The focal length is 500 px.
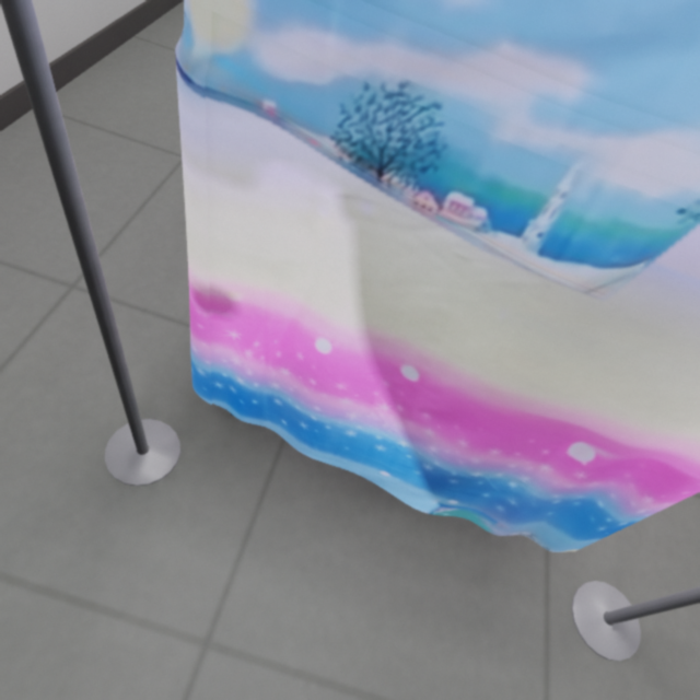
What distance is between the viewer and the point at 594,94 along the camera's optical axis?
0.36m

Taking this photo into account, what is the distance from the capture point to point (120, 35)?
1.85 meters

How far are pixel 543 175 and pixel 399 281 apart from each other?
0.624 ft

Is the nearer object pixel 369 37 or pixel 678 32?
pixel 678 32

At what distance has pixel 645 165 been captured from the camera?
0.39 meters

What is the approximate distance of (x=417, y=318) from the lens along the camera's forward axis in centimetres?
59.4

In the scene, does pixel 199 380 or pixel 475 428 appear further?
pixel 199 380

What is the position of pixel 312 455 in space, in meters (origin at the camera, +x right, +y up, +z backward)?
(-0.070, -0.195, -0.930)

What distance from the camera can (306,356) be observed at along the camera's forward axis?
0.73m

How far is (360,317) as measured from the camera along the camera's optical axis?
24.62 inches

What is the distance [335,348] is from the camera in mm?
685

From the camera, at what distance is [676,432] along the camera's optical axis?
60.7 centimetres

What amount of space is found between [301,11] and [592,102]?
0.774 ft

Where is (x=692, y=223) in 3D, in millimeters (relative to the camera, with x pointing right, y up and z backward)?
(281, 104, -412)

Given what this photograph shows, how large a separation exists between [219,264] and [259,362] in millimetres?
187

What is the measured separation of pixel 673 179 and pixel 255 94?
36.6 cm

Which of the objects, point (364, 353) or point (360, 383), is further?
point (360, 383)

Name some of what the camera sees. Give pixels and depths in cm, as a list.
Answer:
- booth curtain (193, 80): 48.0 cm
